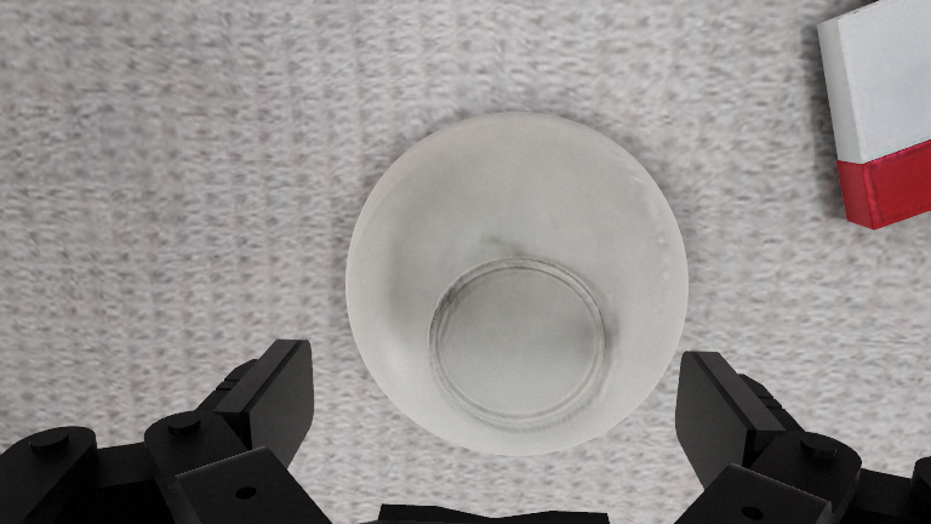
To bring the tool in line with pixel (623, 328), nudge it right.
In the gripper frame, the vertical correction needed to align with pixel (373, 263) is 0.016m up.
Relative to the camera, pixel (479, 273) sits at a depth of 0.168m.
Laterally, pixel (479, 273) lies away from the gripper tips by 0.004m to the left.
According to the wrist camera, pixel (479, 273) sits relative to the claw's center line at 0.018m up.
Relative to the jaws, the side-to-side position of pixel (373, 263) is 0.036m to the left.
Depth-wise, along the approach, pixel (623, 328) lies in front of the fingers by 0.027m.
